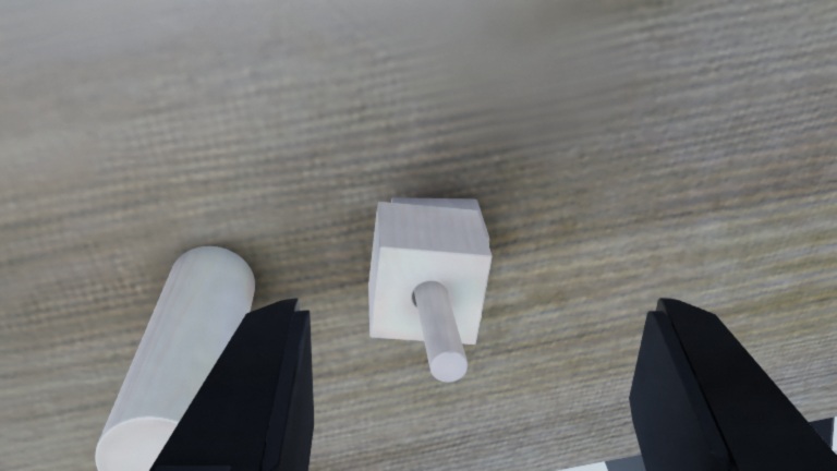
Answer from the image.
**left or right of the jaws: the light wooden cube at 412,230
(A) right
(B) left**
B

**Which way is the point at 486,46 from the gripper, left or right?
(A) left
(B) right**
B

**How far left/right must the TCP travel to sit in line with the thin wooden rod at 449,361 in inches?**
0.1 in left

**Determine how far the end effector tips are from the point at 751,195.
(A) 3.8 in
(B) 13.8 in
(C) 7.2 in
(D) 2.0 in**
C

